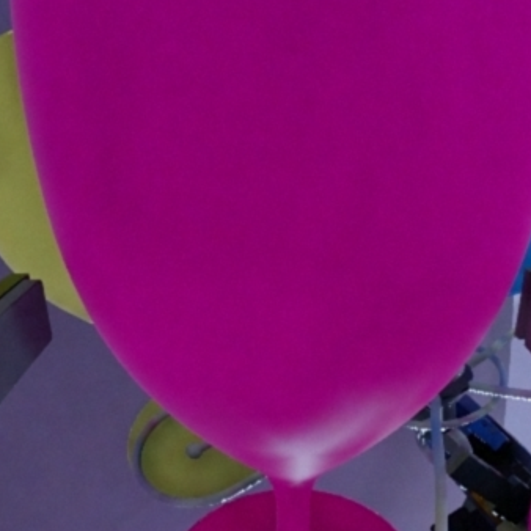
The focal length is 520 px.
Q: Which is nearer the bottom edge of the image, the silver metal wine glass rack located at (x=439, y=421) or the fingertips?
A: the silver metal wine glass rack located at (x=439, y=421)
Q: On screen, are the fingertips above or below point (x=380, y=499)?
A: above
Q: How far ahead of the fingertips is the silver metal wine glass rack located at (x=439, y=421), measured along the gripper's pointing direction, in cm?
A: 6.9
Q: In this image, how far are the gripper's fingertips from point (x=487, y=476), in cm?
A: 16.4
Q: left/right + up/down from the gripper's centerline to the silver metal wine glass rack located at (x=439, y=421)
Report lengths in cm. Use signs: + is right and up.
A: [+5.4, -7.4]
